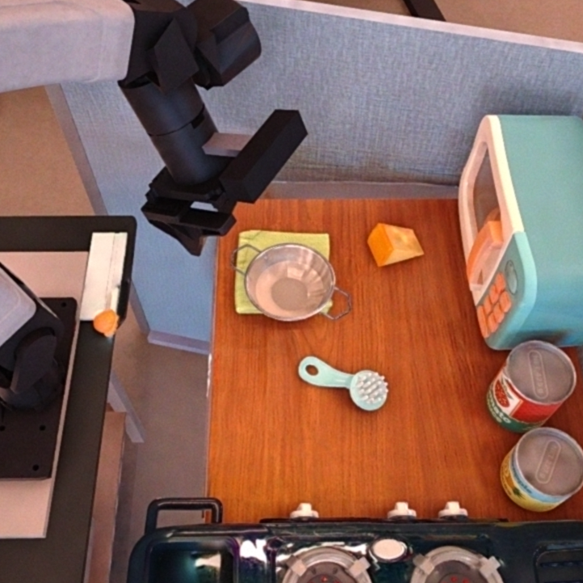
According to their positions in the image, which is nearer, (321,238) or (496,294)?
(496,294)

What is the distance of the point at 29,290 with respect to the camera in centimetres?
64.8

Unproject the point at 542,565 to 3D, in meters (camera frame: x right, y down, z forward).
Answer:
(0.219, 0.240, 0.617)

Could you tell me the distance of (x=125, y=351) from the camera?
1556mm

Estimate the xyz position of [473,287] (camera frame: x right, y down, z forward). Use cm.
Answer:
(19.8, -0.4, 76.6)

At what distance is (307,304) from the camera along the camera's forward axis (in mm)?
785

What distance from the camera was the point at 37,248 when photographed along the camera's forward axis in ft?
2.755

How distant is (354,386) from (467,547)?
0.615ft

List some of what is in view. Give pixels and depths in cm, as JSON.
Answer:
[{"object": "turquoise scrub brush", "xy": [365, 393], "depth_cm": 72.1}, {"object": "tomato sauce can", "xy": [499, 402], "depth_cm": 70.1}, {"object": "silver pan", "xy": [293, 287], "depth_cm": 79.7}, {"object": "yellow cheese", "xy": [387, 238], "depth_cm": 80.3}]

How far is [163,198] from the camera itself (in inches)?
26.43

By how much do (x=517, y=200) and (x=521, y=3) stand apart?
5.708 feet

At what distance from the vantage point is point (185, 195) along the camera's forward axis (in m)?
0.634

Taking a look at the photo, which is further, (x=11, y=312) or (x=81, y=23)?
(x=11, y=312)

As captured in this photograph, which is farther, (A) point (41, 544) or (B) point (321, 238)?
(B) point (321, 238)

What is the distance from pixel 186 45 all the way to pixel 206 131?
91 millimetres

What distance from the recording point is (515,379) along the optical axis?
67.2 centimetres

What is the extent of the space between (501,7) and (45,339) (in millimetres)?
1963

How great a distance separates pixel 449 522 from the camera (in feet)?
2.103
